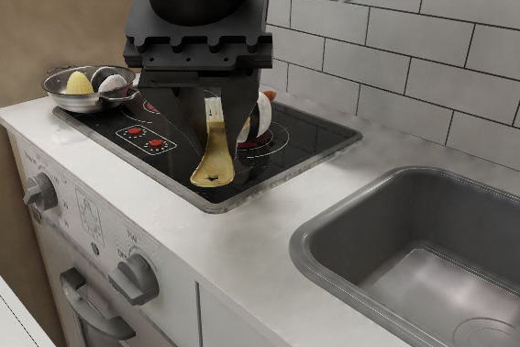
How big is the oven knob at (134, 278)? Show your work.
Actual span ~ 3.9 cm
Edges: (119, 261), (153, 299)
Span in pixels = sqrt((153 - 119)**2 + (299 - 261)**2) = 51 px
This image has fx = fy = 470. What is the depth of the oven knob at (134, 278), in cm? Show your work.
Distance from the camera = focal length * actual span / span in pixels = 470 * 3.9 / 51 = 35.9 cm
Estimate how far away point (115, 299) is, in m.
0.445
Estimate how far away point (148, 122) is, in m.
0.471
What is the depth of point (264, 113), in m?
0.419
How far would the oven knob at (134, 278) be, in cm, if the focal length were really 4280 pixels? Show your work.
Distance from the camera = focal length * actual span / span in pixels = 4280 * 3.9 / 51 = 327.3 cm
